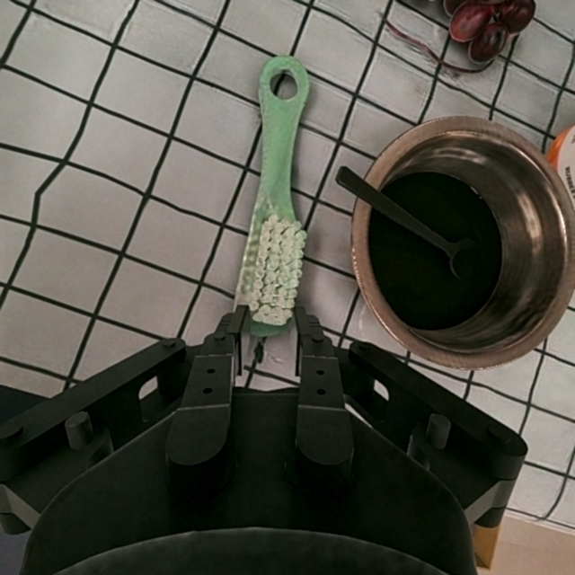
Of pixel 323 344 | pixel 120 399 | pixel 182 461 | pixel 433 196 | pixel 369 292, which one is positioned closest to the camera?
pixel 182 461

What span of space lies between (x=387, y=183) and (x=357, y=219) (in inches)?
2.24

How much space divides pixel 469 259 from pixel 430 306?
0.137 ft

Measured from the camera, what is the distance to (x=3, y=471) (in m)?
0.06

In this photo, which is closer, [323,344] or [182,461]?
[182,461]

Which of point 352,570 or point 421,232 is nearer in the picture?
point 352,570

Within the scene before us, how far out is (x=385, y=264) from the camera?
17.3 centimetres

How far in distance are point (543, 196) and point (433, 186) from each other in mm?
57

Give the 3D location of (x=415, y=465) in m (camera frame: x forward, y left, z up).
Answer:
(0.062, -0.029, -0.040)

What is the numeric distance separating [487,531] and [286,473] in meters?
0.97

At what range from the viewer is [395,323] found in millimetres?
137

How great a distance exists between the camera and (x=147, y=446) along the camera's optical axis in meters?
0.06

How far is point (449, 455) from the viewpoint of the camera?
73mm

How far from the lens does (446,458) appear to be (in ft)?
0.23

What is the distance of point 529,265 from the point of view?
168 millimetres

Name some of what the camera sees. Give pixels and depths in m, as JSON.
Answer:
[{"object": "dark spoon", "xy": [358, 189], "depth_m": 0.127}, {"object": "green brush", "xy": [272, 223], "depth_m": 0.148}]

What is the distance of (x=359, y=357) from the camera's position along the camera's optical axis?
10.3cm

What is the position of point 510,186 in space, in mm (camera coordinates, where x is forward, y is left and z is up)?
(166, -134, 61)
